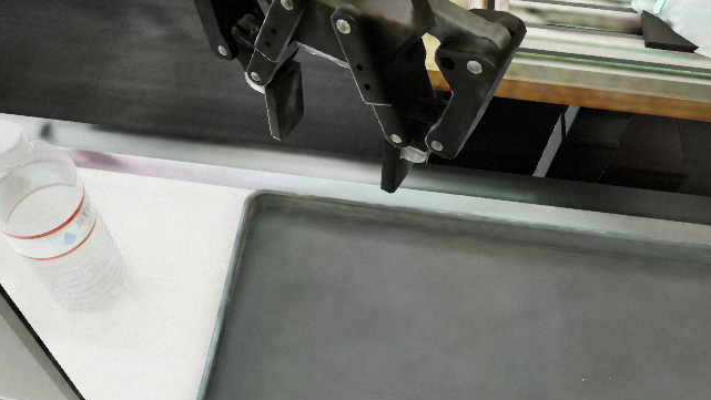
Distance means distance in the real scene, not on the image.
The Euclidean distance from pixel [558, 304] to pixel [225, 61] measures 1314 mm.
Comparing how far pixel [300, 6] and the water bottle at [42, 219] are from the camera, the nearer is pixel [300, 6].
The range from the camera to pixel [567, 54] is 690 mm.
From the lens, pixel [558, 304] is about 547 mm away.
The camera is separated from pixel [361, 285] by 548 mm.
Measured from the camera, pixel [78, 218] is 430 mm away.
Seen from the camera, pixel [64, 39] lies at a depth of 1707 mm.
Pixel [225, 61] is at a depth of 1686 mm.
